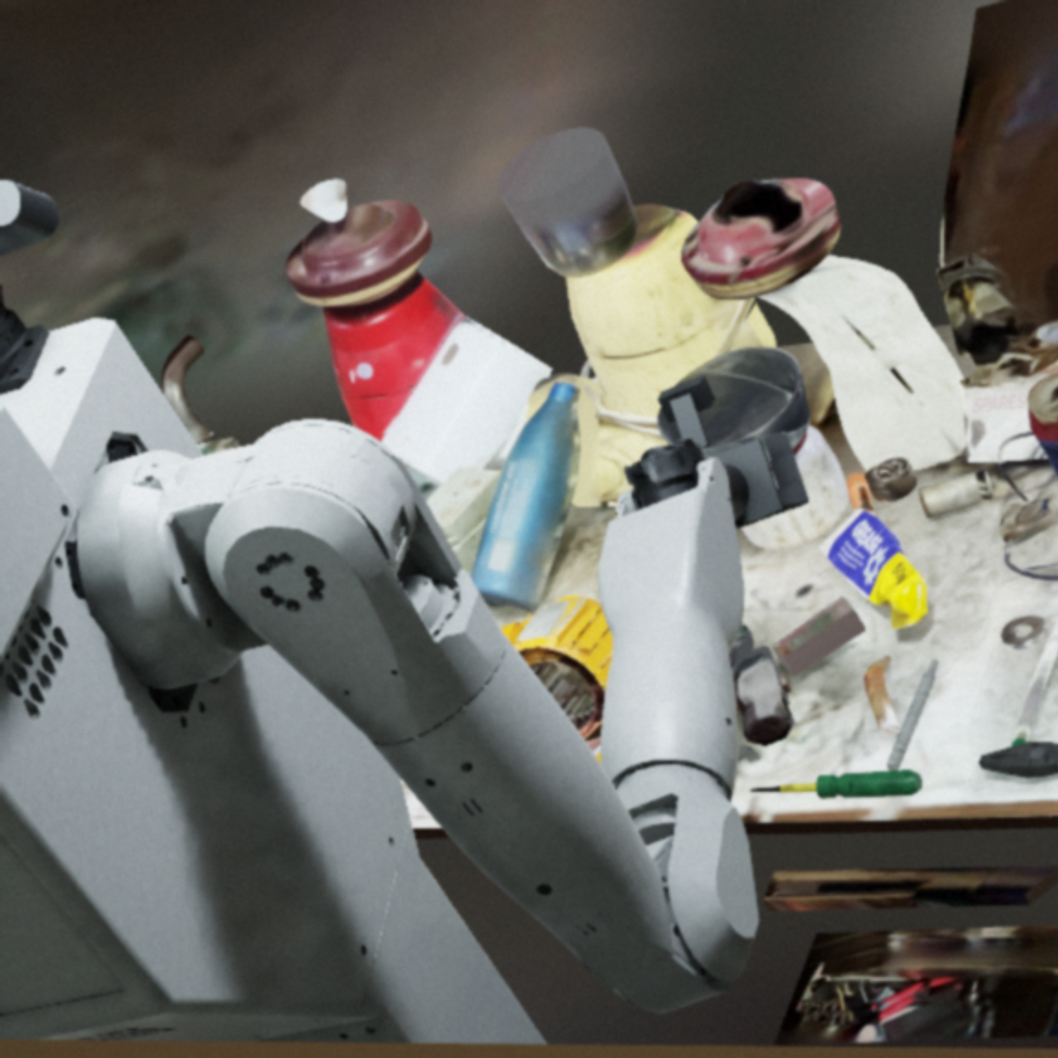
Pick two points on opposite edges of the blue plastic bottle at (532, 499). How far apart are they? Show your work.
Actual size: about 23.4 cm
Opposite edges: (497, 605), (565, 402)
Apparent size = sqrt((565 - 497)^2 + (605 - 402)^2) = 214 px
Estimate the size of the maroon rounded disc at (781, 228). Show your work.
Actual size: about 16.7 cm
Opposite edges: (681, 262), (837, 210)
Apparent size = sqrt((837 - 681)^2 + (262 - 210)^2) = 164 px
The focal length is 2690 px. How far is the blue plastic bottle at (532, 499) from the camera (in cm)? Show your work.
Distance = focal length * actual size / apparent size = 2690 * 23.4 / 214 = 294.1 cm
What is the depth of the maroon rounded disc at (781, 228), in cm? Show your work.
Distance = focal length * actual size / apparent size = 2690 * 16.7 / 164 = 273.9 cm
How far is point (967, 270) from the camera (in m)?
2.732
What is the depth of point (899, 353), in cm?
273.6
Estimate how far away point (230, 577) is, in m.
1.699
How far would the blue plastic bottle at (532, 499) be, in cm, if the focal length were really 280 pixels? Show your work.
Distance = focal length * actual size / apparent size = 280 * 23.4 / 214 = 30.6 cm
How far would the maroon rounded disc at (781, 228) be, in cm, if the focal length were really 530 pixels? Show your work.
Distance = focal length * actual size / apparent size = 530 * 16.7 / 164 = 54.0 cm
